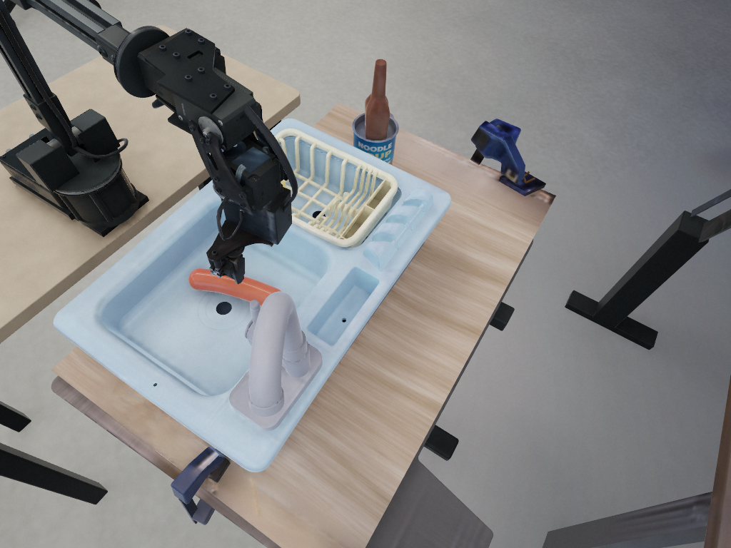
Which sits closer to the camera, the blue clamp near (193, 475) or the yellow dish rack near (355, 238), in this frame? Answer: the blue clamp
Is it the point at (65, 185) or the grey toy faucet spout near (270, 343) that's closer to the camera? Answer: the grey toy faucet spout near (270, 343)
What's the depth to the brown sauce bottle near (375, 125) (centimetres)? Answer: 63.5cm
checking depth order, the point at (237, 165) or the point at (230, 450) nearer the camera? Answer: the point at (237, 165)
